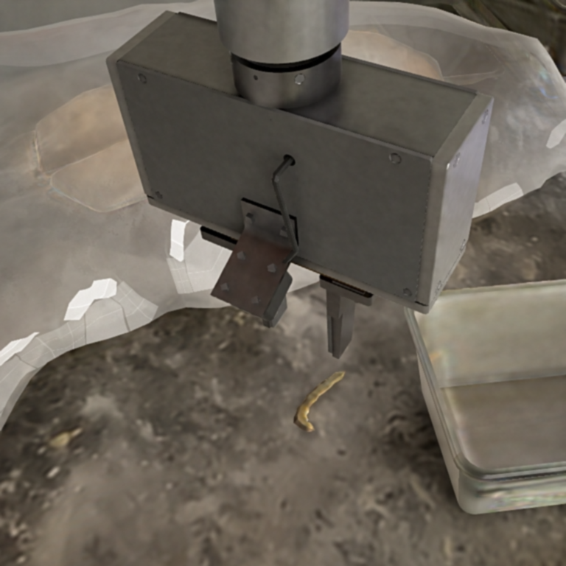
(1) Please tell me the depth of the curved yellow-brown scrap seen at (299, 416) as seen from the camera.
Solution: 47 centimeters
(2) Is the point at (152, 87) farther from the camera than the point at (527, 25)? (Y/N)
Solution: N
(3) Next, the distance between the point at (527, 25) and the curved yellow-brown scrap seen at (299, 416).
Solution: 49 centimeters
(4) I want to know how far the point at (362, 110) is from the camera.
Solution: 26 centimeters
